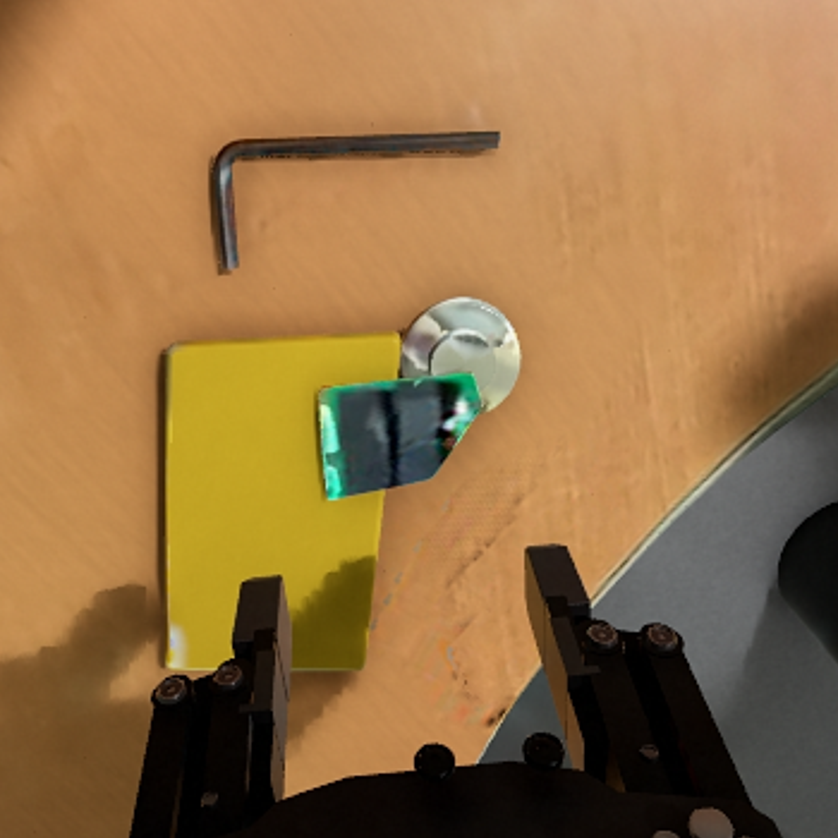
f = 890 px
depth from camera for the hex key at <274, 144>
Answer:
21cm
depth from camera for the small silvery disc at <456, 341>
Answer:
22cm
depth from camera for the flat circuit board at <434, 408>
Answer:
23cm
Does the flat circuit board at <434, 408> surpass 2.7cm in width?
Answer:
Yes
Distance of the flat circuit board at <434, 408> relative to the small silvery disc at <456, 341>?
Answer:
2cm
